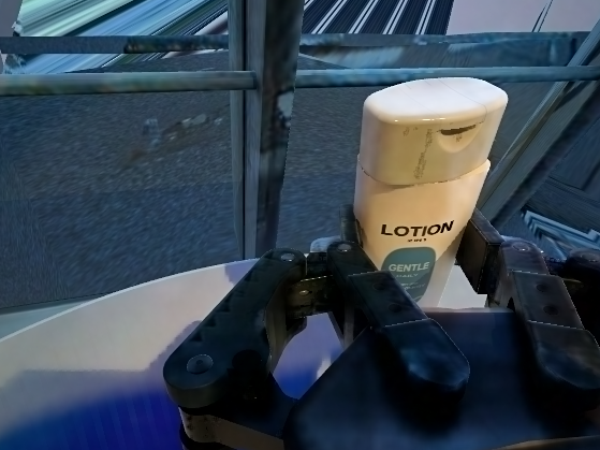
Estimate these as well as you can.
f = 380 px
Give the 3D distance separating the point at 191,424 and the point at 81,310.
approximately 23.5 cm
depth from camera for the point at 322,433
approximately 6.6 cm
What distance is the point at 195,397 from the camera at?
approximately 7.5 cm
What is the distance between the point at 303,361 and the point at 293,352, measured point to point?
approximately 0.9 cm
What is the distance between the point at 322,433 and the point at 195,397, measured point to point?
approximately 2.7 cm
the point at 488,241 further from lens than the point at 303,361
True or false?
false
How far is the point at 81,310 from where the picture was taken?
approximately 27.2 cm
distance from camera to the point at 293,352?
approximately 27.0 cm
